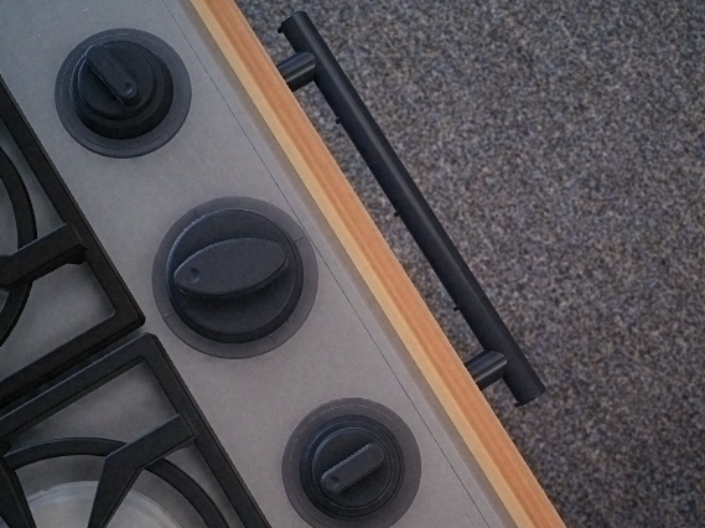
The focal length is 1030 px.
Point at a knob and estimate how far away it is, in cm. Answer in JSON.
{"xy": [136, 94], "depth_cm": 35.5}
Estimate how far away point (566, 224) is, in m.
0.946
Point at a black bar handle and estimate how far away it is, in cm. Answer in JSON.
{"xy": [467, 294], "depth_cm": 44.4}
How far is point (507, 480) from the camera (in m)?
0.379
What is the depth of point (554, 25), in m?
0.973
